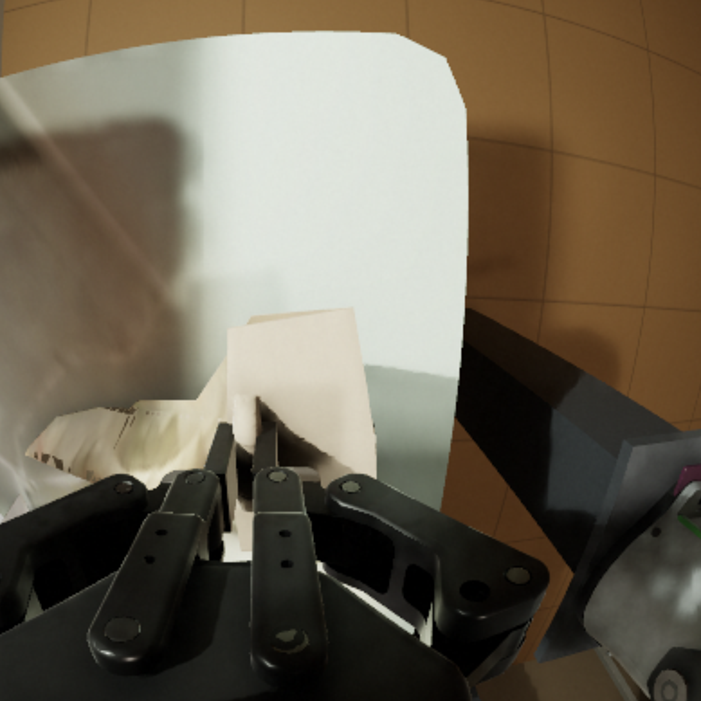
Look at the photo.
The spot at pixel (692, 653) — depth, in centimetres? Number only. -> 20.2
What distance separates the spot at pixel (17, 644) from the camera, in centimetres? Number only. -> 5.3
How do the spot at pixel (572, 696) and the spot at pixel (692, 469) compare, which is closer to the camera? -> spot at pixel (692, 469)
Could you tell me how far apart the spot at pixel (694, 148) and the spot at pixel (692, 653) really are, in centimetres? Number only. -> 133.9
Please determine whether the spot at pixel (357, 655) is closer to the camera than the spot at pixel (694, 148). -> Yep.
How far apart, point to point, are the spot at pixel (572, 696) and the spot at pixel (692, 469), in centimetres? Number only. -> 168.0
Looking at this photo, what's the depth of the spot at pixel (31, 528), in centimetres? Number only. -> 8.0
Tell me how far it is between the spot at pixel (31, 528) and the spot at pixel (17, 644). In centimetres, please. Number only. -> 3.3
